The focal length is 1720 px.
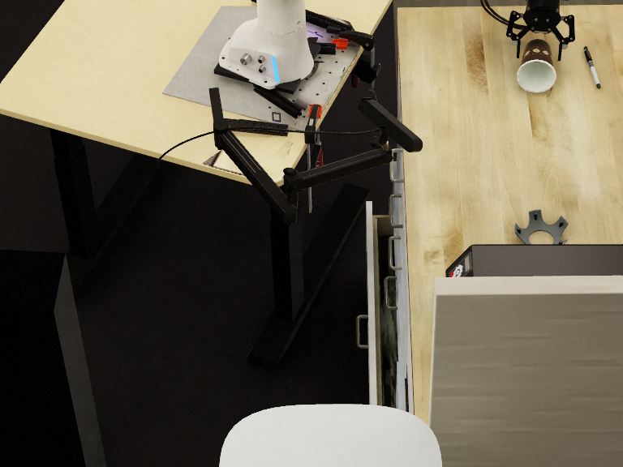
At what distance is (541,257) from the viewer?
3.303 m

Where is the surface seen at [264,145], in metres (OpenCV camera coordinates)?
(-0.109, -0.201, 3.927)

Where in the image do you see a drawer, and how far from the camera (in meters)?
(371, 229), 4.417 meters

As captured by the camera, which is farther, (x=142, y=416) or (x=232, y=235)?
(x=232, y=235)

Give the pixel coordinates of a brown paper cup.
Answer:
(535, 70)

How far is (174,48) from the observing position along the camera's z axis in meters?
4.161

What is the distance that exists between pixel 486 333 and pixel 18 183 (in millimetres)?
2951

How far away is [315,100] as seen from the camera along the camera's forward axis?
4.015 m

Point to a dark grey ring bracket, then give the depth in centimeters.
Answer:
[559,229], 353.1 centimeters

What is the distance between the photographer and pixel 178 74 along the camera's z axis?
4.088 m

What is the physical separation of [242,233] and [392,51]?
0.867 metres

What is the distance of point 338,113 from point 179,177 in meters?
0.525

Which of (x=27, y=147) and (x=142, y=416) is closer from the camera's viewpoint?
(x=142, y=416)

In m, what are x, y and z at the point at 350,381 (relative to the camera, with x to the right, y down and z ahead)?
(0.099, 0.381, 4.413)

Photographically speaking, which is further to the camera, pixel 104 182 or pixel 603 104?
pixel 104 182

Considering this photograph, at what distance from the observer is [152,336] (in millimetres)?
4530

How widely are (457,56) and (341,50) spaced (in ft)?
1.111

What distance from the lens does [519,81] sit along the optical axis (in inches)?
150.29

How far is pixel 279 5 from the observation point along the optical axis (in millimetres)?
3848

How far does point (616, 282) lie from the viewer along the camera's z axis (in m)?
2.134
